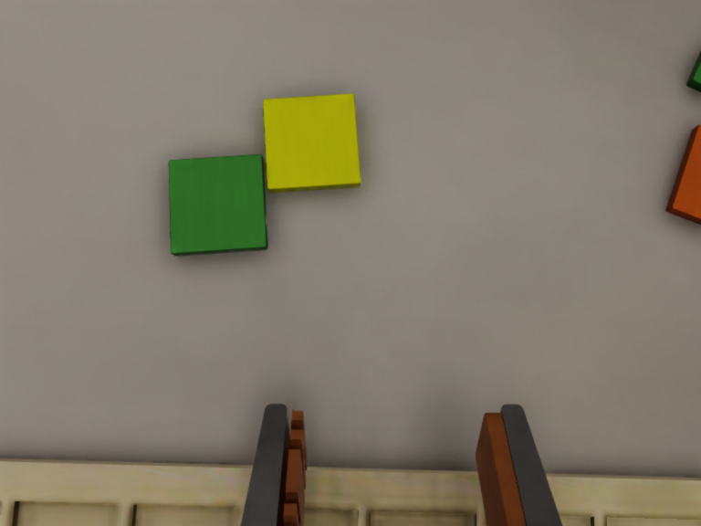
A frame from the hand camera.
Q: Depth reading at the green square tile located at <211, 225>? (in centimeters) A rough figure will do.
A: Approximately 17 centimeters.
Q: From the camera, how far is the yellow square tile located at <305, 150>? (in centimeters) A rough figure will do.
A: Close to 17 centimeters.
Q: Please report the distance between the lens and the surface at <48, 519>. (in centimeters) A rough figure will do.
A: 15 centimeters or so.
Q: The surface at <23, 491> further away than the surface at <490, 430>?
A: Yes.
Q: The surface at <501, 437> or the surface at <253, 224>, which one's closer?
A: The surface at <501, 437> is closer to the camera.
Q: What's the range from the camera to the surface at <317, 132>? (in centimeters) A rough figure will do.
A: Somewhere near 17 centimeters.
